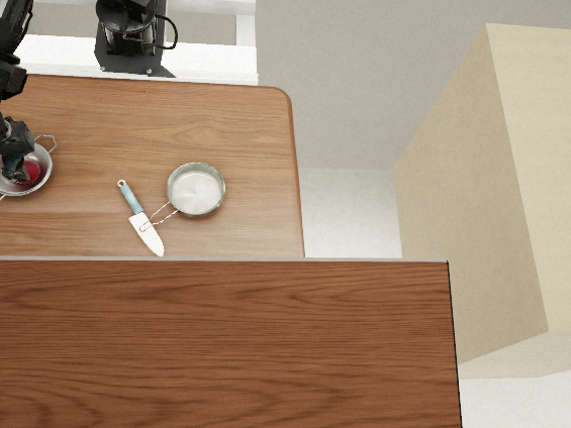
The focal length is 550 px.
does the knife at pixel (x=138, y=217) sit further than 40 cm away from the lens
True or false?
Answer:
true
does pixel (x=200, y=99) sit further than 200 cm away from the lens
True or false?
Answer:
false
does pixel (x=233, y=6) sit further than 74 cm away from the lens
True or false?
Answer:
true
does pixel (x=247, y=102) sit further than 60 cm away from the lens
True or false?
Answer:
true
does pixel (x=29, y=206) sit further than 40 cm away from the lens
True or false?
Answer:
true
